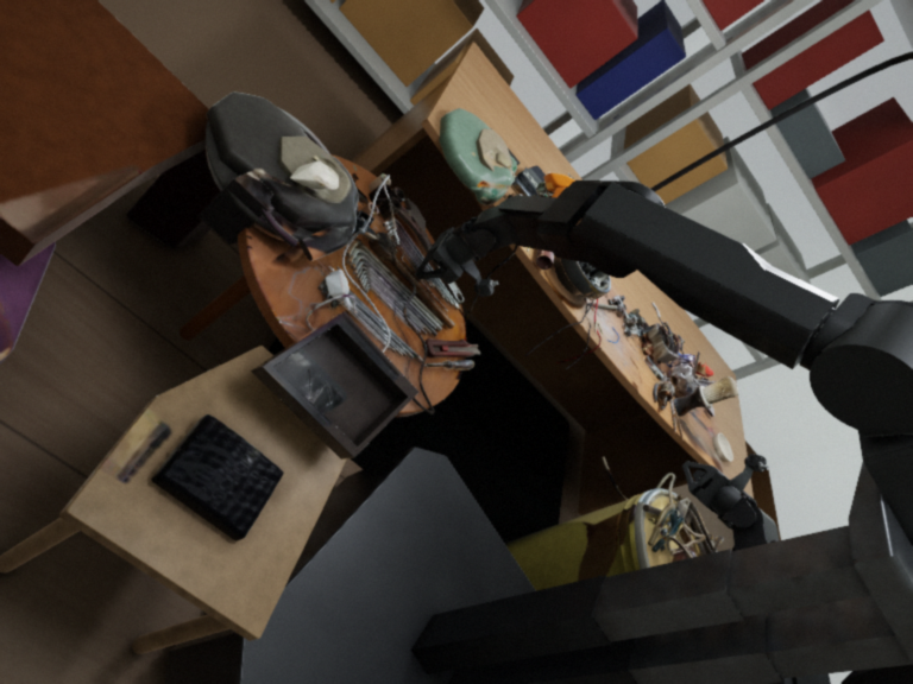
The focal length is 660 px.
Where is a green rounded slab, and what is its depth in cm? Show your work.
Location: (474, 143)
Endpoints: (443, 115), (507, 190)
Span in pixels = √((507 − 443)² + (190 − 115)²) = 99 px
Actual span ≈ 18.5 cm
Distance = focal length × actual span / span in pixels = 660 × 18.5 / 99 = 123.3 cm
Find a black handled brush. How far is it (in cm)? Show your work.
Location: (722, 388)
Endpoints: (675, 407), (736, 385)
Span in pixels = √((736 − 675)² + (407 − 385)²) = 65 px
Actual span ≈ 14.6 cm
Distance = focal length × actual span / span in pixels = 660 × 14.6 / 65 = 148.2 cm
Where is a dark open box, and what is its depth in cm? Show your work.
Location: (338, 342)
Endpoints: (297, 340), (384, 427)
Span in pixels = √((384 − 297)² + (427 − 340)²) = 123 px
Actual span ≈ 18.1 cm
Distance = focal length × actual span / span in pixels = 660 × 18.1 / 123 = 97.1 cm
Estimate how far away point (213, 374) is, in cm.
91.3
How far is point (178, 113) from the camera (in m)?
1.014
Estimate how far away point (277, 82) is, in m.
1.828
